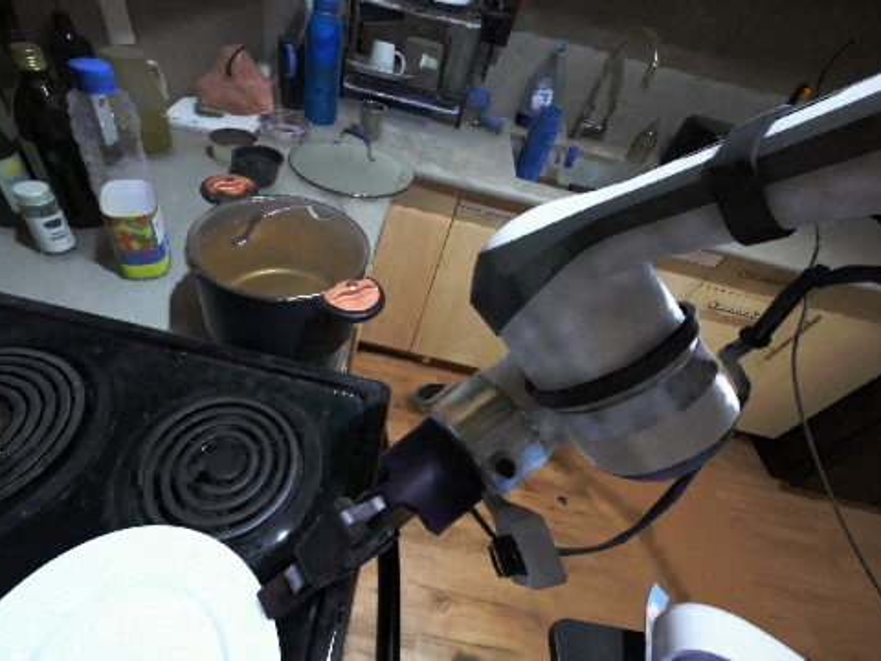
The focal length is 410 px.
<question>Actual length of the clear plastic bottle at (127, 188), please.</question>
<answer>Approximately 24.1 cm.</answer>
